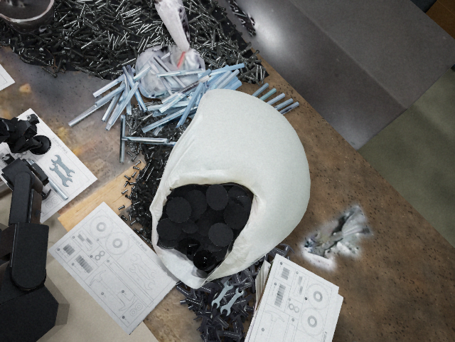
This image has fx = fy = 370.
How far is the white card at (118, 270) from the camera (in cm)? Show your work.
Real size ≈ 37.0 cm
Edges: (76, 225), (153, 307)
Size in pixels = √((153 - 76)² + (307 - 225)²) = 112 px
Distance = focal length × real size / size in pixels = 370 × 37.0 / 112 = 122.2 cm
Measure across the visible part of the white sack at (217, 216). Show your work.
Real size ≈ 62.8 cm
Edges: (181, 281), (278, 111)
Size in pixels = √((278 - 181)² + (281 - 111)²) = 196 px
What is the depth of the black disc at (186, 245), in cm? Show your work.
Real size ≈ 6.3 cm
Edges: (179, 242), (196, 250)
Size in pixels = √((196 - 179)² + (250 - 242)²) = 19 px
Distance = focal length × real size / size in pixels = 370 × 6.3 / 19 = 122.7 cm
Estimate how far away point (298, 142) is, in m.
1.233
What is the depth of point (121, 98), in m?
1.420
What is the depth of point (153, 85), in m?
1.422
